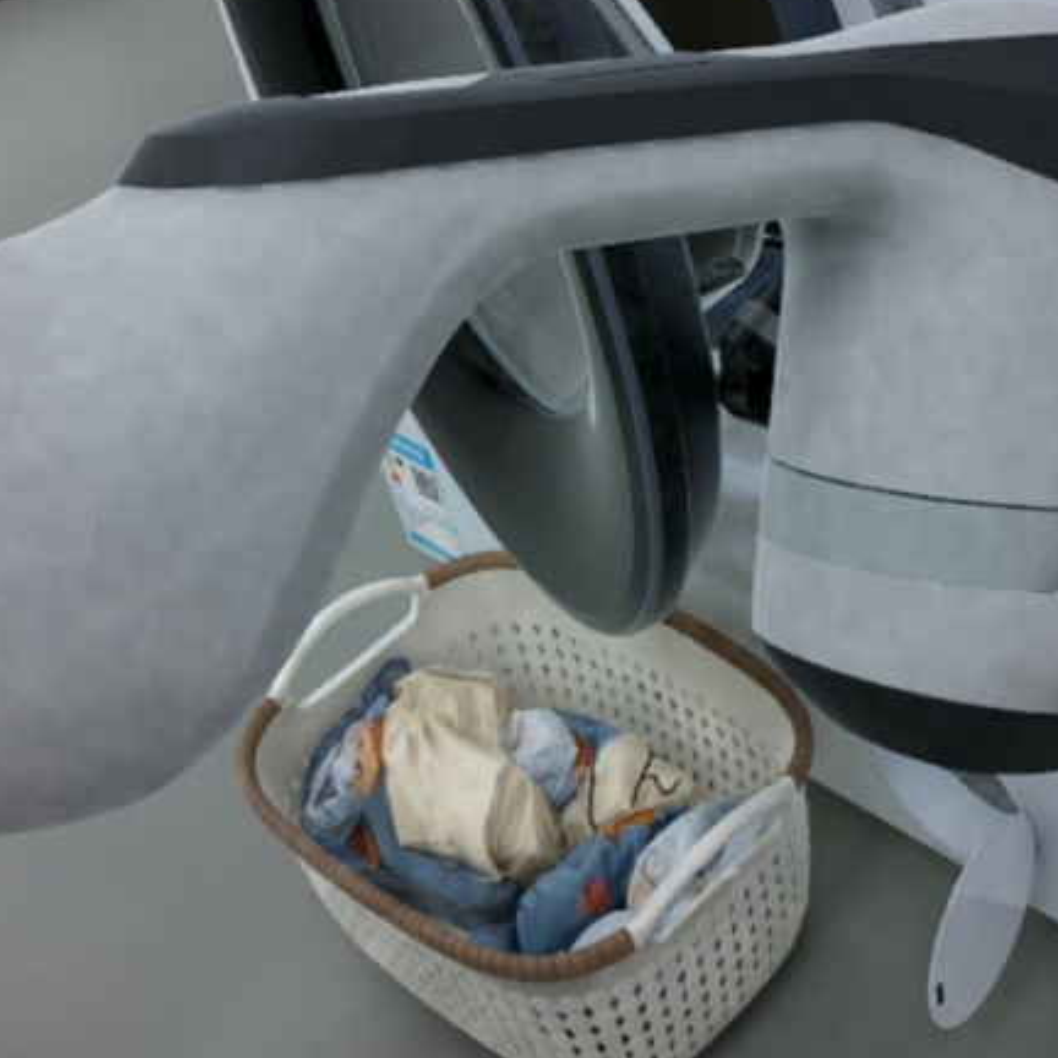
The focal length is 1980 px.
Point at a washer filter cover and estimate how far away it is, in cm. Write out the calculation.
Pixel: (988, 875)
Endpoints: (946, 1028), (1017, 815)
Apparent size = sqrt((1017 - 946)**2 + (1028 - 815)**2) = 225 px
Physical size ~ 10.8 cm
Depth = focal length * physical size / apparent size = 1980 * 10.8 / 225 = 95.0 cm
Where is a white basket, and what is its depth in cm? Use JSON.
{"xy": [285, 738], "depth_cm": 111.3}
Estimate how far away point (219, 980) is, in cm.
115.5
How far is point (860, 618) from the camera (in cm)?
45.7
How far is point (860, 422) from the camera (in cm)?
45.2
